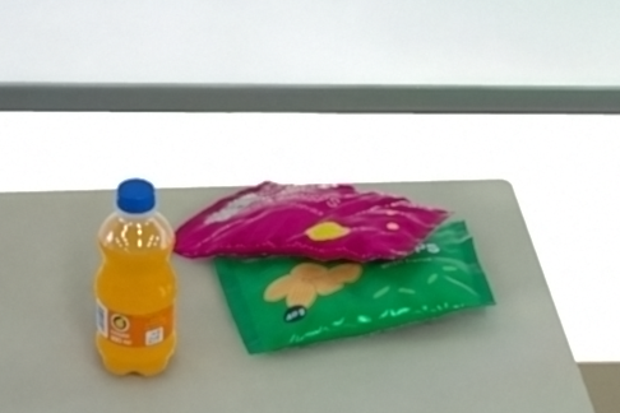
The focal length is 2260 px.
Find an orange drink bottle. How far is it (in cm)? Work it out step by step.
Location: (146, 302)
Edge pixels: (94, 288), (175, 286)
Size in the image = √((175 - 94)² + (288 - 286)²) = 81 px
Physical size ≈ 6.0 cm
Distance = focal length · physical size / size in the image = 2260 · 6.0 / 81 = 167.4 cm
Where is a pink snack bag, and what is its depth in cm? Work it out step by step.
Location: (361, 226)
Edge pixels: (187, 219), (445, 221)
Size in the image = √((445 - 187)² + (221 - 219)²) = 258 px
Physical size ≈ 21.5 cm
Distance = focal length · physical size / size in the image = 2260 · 21.5 / 258 = 188.3 cm
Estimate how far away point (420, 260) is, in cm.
180.8
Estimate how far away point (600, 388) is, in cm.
244.7
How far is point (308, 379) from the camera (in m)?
1.728
